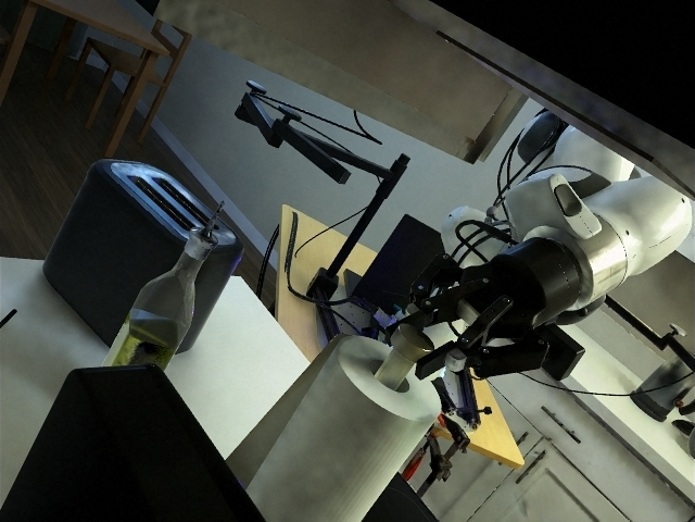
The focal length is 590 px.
depth reading for the glass olive oil bottle @ x=165, y=327 (mm): 644
Distance (the paper towel roll @ x=412, y=343, the glass olive oil bottle @ x=165, y=327) (mm): 302
point x=227, y=30 camera range (mm): 290
the paper towel roll @ x=412, y=343 vs point x=70, y=500 nearer: point x=70, y=500
